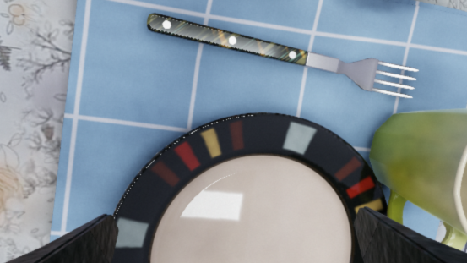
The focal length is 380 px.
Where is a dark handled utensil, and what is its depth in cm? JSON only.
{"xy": [193, 33], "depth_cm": 26.1}
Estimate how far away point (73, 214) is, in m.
0.266
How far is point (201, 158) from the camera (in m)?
0.268
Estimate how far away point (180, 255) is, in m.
0.283
